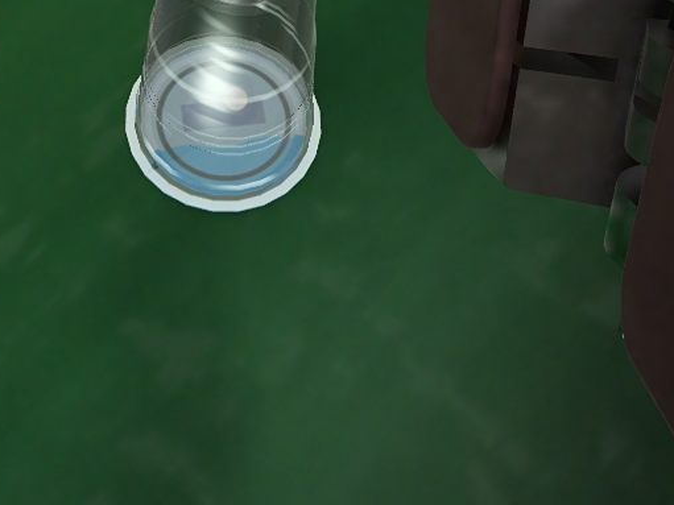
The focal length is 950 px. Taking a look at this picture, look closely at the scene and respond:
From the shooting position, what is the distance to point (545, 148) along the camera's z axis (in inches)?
4.57

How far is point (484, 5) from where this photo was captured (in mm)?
117

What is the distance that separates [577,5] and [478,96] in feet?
0.06

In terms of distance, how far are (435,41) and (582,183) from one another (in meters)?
0.03

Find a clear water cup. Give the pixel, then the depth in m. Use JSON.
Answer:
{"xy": [219, 114], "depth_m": 0.252}

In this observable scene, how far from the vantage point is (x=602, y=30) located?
108 millimetres

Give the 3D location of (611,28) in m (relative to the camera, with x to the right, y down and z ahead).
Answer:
(0.030, -0.025, 0.108)

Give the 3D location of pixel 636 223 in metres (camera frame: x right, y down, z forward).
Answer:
(0.025, -0.002, 0.083)

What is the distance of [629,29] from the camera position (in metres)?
0.11

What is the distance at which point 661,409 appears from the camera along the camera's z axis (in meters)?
0.08

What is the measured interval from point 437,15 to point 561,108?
1.24 inches

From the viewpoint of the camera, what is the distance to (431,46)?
0.460 feet

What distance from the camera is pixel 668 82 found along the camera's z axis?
0.08 metres

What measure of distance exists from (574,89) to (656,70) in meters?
0.01

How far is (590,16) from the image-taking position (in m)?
0.11
